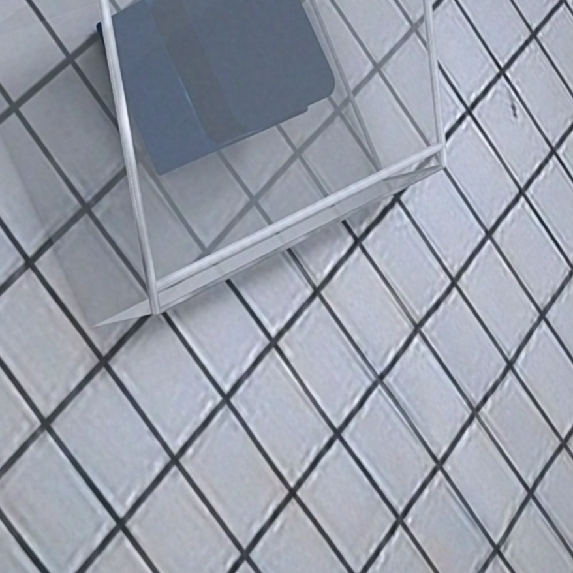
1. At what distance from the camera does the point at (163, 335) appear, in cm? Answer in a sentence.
The distance between the lens and the point at (163, 335) is 80.5 cm.
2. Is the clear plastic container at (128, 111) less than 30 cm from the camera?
nope
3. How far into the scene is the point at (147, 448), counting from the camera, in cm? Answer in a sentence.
The depth at the point at (147, 448) is 78.5 cm.
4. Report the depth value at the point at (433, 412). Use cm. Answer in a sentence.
Measured from the camera, the point at (433, 412) is 90.2 cm away.
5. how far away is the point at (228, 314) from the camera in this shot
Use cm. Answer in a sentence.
From where the picture was taken, the point at (228, 314) is about 83.2 cm away.
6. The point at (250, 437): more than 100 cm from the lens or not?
nope
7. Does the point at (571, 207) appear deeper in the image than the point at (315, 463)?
yep
